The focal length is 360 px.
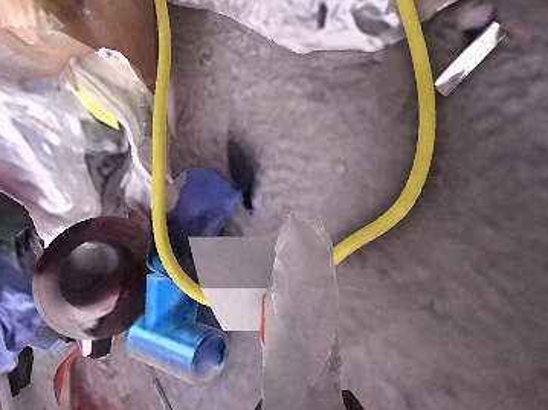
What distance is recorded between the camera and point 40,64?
0.224 m

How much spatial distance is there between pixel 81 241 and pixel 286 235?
0.201m

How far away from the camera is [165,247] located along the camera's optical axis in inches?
8.43

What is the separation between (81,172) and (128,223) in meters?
0.058

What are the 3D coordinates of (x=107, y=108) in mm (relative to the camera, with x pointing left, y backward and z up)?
(106, -243, 62)

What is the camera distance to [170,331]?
222mm

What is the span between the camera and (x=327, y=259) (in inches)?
3.64

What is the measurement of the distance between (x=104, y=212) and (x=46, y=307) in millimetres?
76

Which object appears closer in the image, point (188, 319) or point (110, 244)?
point (188, 319)

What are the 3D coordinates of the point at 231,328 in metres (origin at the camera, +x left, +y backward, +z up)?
(0.013, -0.118, -0.040)

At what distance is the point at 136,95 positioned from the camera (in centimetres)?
23.2

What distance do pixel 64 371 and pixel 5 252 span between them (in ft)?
0.379

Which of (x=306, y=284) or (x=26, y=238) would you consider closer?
(x=306, y=284)

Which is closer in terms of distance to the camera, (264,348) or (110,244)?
(264,348)

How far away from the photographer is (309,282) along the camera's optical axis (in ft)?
0.286

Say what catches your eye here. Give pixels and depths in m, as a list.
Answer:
- blue cloth [3, 282]: 0.280 m

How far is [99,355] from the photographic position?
0.289 metres

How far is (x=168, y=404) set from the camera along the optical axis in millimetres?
253
